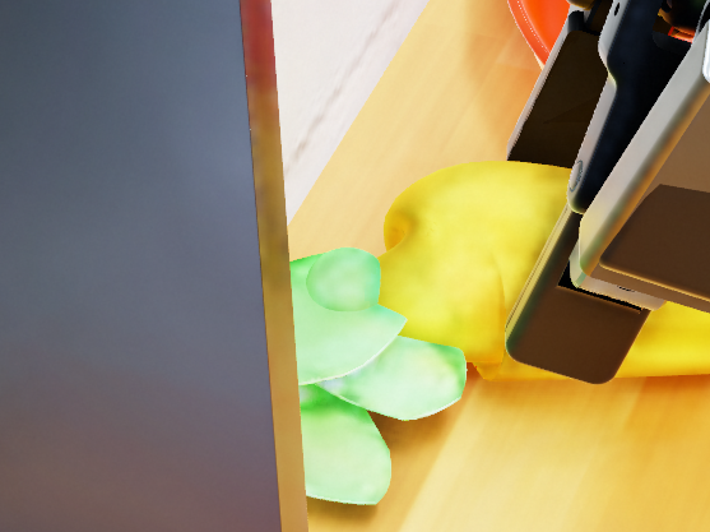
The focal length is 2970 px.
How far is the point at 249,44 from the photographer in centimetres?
43.4

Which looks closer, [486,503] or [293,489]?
[293,489]

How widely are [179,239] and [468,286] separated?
9.9 cm

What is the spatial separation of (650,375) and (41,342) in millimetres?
133

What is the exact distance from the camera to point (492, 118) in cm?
63.0

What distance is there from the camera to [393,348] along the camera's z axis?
55.2cm

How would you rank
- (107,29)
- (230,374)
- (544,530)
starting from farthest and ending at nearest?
(544,530) → (230,374) → (107,29)

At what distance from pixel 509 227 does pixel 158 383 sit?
91 mm

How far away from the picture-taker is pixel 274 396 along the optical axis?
1.567 ft

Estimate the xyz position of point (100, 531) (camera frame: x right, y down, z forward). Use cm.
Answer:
(-4.4, 4.6, 51.3)

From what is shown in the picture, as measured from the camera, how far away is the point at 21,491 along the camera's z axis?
51.4 cm

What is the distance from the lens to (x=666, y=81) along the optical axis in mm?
501

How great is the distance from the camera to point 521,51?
0.648 metres

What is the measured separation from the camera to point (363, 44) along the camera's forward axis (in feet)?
2.054

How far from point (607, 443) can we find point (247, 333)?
110mm

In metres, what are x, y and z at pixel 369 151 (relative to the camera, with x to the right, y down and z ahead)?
(0.003, -0.024, 0.622)

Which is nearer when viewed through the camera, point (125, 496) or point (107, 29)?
point (107, 29)

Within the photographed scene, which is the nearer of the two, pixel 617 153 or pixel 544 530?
pixel 617 153

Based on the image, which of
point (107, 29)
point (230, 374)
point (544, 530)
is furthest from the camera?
point (544, 530)

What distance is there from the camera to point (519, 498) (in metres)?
0.544

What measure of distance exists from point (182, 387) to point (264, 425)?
0.015m

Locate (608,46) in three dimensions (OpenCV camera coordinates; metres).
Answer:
(0.043, -0.037, 0.501)

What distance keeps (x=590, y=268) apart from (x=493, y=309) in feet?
0.183
